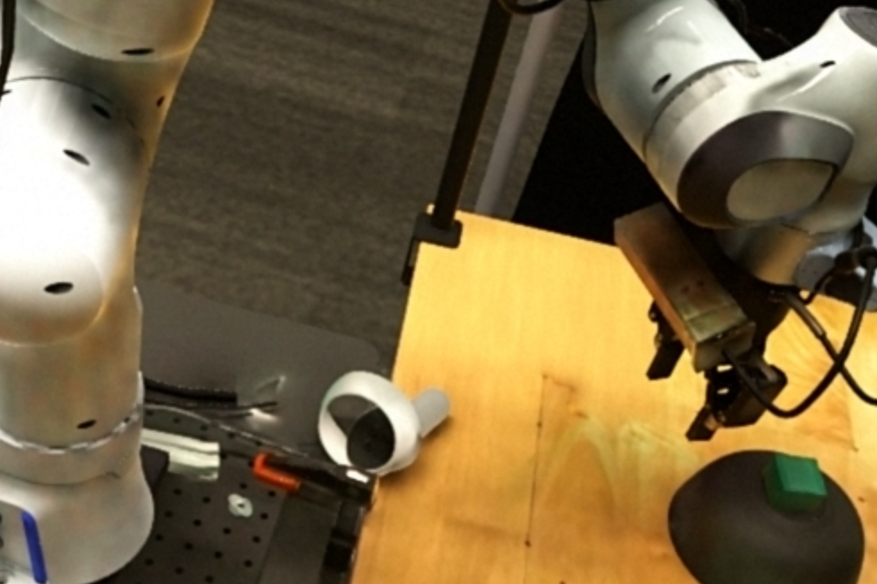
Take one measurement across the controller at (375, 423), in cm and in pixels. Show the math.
True span ≈ 9.7 cm
Edges: (319, 411), (425, 435)
Span in pixels = √((425 - 319)² + (435 - 411)²) = 109 px
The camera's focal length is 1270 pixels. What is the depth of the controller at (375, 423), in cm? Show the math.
Depth = focal length · true span / span in pixels = 1270 · 9.7 / 109 = 113.0 cm
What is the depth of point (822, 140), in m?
0.775
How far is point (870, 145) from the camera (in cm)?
80.2
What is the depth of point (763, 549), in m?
1.039
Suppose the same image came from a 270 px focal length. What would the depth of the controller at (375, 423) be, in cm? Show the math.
Depth = focal length · true span / span in pixels = 270 · 9.7 / 109 = 24.0 cm
